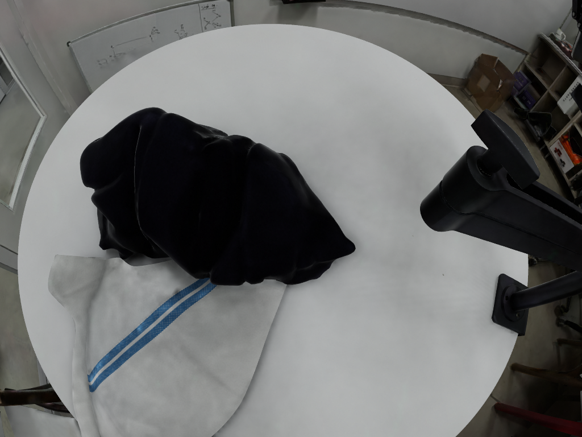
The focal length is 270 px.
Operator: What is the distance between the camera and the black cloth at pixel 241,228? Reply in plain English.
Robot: That's 22.3 cm.
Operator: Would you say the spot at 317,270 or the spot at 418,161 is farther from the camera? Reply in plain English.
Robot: Farther: the spot at 418,161
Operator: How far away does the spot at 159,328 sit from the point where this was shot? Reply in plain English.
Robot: It's 22.6 cm away.
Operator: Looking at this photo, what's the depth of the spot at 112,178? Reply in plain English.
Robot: About 22.4 cm.
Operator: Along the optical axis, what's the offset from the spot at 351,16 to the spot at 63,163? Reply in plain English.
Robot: I'd say -79.8 cm.
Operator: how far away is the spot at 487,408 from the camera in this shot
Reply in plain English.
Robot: 76.3 cm from the camera.
